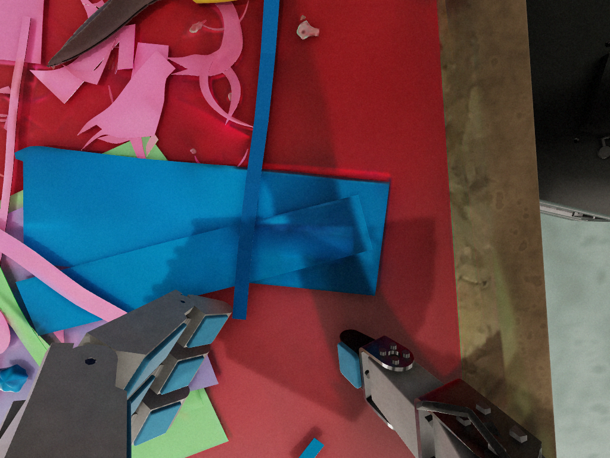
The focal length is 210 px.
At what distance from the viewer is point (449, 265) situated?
158 mm

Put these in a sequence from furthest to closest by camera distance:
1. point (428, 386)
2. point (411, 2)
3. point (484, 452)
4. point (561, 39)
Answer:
1. point (561, 39)
2. point (411, 2)
3. point (428, 386)
4. point (484, 452)

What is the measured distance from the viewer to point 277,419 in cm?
17.0

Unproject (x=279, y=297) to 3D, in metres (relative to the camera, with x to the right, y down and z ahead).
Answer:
(-0.020, 0.053, 0.162)

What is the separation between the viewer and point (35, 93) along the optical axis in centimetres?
15.5

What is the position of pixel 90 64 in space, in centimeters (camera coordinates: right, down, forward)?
(-15.2, -11.7, 14.9)

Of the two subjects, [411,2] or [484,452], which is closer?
[484,452]

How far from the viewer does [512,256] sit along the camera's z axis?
0.157 m

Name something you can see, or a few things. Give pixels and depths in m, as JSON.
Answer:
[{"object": "thin pink strip", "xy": [10, 132], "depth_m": 0.150}, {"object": "scissors", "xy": [104, 22], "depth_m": 0.140}, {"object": "long blue paper strip", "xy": [261, 120], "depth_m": 0.147}, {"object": "pink paper strip", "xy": [68, 284], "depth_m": 0.149}, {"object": "pink paper offcut", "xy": [53, 81], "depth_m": 0.150}]

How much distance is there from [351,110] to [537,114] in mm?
639

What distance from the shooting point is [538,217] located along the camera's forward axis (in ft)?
0.506

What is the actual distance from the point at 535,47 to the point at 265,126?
0.732 metres

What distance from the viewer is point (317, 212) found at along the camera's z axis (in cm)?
14.9

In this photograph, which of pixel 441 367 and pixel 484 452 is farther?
pixel 441 367

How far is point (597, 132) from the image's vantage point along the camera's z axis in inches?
19.10

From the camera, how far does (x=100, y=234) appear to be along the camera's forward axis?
154 millimetres

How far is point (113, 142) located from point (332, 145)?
0.160 m

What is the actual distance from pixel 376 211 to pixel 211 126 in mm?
135
